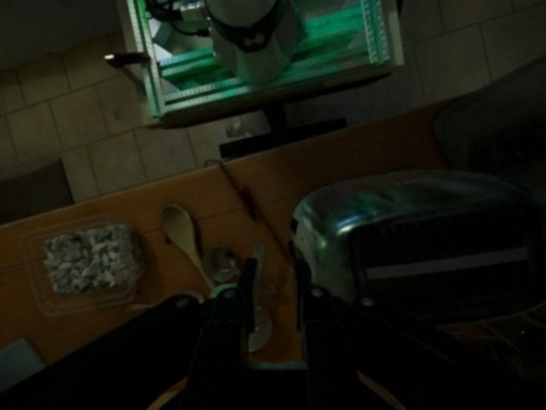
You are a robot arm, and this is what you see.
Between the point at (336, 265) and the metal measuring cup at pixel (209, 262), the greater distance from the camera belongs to the metal measuring cup at pixel (209, 262).
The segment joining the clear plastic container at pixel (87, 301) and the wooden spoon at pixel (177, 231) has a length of 17 cm.
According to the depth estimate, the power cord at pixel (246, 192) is 39 cm from the camera.
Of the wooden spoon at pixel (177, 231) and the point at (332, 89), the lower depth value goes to the wooden spoon at pixel (177, 231).
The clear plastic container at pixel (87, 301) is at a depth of 37 cm.
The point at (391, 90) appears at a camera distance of 117 cm.
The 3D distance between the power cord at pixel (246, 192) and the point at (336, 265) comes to 22 cm.
